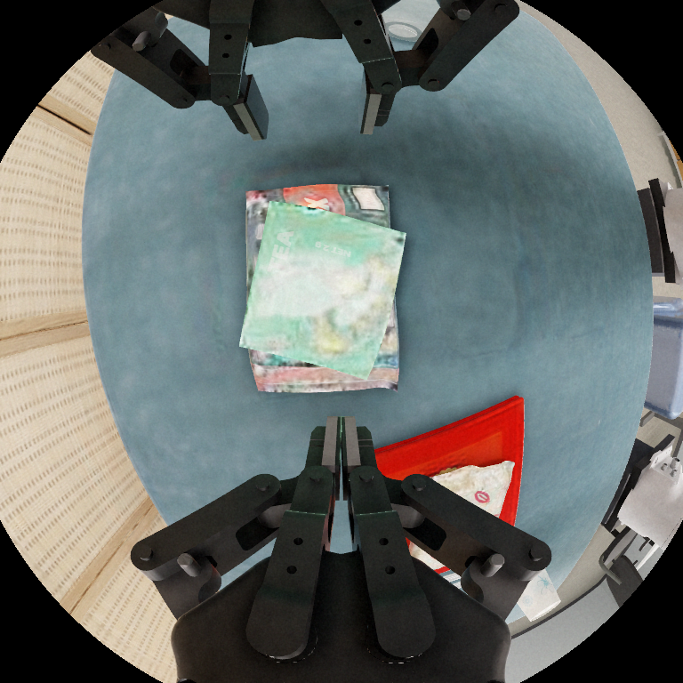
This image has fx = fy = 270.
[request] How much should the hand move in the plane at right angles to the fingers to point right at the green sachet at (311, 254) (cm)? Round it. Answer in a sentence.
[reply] Pointing the fingers straight at the green sachet at (311, 254) calls for a shift of 2 centimeters to the left and 9 centimeters up.
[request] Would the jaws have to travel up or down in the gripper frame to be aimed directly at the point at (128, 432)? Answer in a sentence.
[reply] To aim directly at the point at (128, 432), the end effector must shift, in its own frame, down.
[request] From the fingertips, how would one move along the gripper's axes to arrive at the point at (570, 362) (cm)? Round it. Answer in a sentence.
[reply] Getting the fingertips onto the point at (570, 362) requires moving 23 centimeters to the right, 0 centimeters up and 7 centimeters forward.
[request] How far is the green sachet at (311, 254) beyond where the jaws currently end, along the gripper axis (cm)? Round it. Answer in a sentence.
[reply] Along where the gripper points, the separation between its tips and the green sachet at (311, 254) is 6 centimeters.
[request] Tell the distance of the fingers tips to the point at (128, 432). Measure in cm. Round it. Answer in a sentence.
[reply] The straight-line distance between the gripper tips and the point at (128, 432) is 23 centimeters.
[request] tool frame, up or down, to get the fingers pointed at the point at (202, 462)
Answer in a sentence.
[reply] To aim directly at the point at (202, 462), the end effector must shift, in its own frame, down.
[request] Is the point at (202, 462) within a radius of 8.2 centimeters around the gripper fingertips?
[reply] Nope
